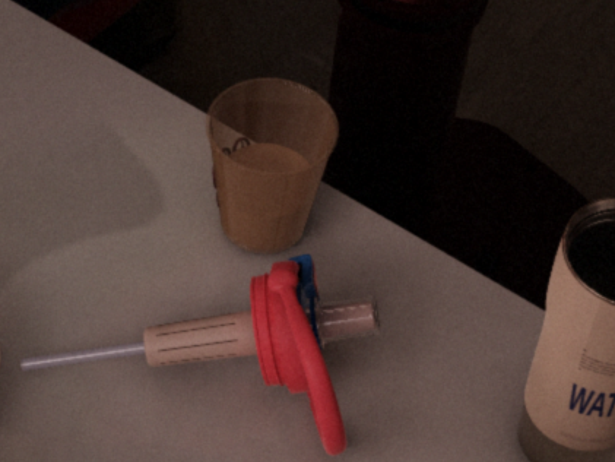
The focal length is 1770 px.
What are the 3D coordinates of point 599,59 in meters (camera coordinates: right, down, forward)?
(0.434, -0.255, 2.630)

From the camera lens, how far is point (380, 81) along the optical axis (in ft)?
5.523

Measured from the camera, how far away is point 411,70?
1667 millimetres

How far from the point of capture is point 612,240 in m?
1.094

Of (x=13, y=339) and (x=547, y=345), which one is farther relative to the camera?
(x=13, y=339)

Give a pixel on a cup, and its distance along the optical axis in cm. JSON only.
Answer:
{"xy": [266, 203], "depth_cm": 122.1}

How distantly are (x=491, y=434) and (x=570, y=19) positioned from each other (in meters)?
1.578

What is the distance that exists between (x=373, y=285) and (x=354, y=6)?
0.449 m

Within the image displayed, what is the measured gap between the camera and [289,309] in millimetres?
1119

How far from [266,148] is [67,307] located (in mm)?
184

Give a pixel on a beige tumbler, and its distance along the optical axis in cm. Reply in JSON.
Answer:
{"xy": [576, 369], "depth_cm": 107.9}

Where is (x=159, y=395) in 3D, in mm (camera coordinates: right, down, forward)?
(-99, 111, 1192)

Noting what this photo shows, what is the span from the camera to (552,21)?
267.4 centimetres

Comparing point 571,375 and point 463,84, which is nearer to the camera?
point 571,375

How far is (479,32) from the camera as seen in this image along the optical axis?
8.676 ft

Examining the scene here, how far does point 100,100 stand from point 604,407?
48.0 centimetres

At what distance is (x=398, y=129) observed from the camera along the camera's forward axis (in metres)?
1.729

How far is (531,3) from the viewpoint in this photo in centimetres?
269.5

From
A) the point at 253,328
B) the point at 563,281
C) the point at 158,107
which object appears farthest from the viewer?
the point at 158,107
